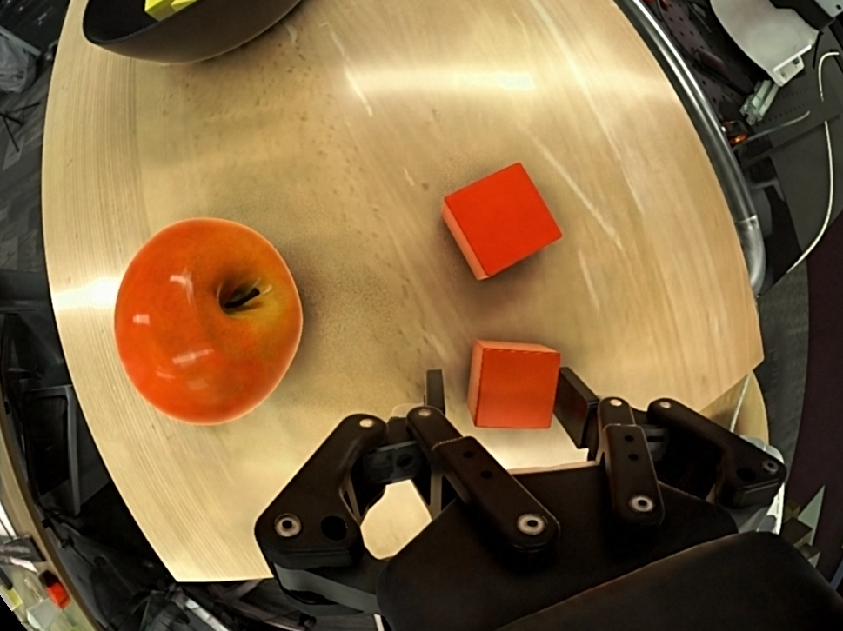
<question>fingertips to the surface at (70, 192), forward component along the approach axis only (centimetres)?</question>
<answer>about 2.4 centimetres</answer>
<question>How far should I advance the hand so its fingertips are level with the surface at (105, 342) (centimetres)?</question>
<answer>about 0.5 centimetres</answer>
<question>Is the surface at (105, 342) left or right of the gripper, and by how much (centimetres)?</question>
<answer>23.5 centimetres left</answer>
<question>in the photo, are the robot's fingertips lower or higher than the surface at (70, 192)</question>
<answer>lower</answer>
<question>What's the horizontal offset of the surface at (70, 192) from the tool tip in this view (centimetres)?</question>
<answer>29.1 centimetres left</answer>
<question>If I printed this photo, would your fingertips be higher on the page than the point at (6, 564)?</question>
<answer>yes</answer>
